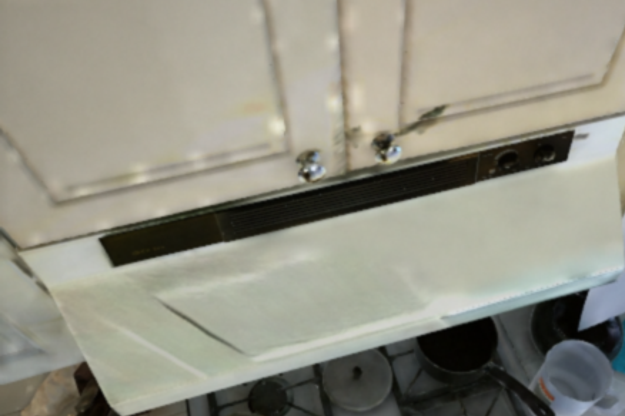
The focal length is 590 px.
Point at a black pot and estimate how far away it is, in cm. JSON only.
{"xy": [453, 345], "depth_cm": 137.8}
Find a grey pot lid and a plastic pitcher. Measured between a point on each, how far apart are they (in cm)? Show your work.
Grey pot lid: pixel (361, 388), depth ~ 132.7 cm
Plastic pitcher: pixel (560, 381), depth ~ 134.8 cm
Difference across the image ~ 45.1 cm
Depth difference = 134.8 - 132.7 = 2.1 cm
Distance = sqrt(difference across the image**2 + depth difference**2) = sqrt(45.1**2 + 2.1**2) = 45.1 cm
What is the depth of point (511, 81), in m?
0.656
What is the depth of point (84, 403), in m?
1.040
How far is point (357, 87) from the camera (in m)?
0.602
